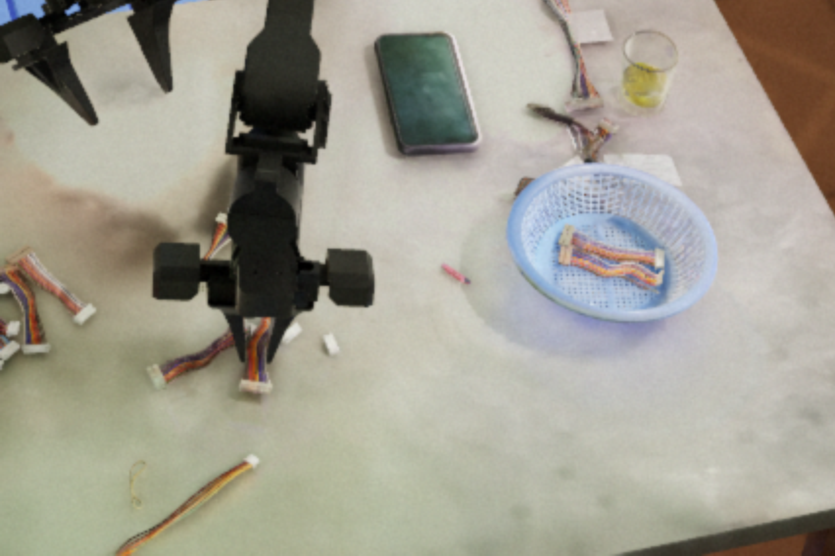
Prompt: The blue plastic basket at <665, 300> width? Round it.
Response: Roughly 0.2 metres.

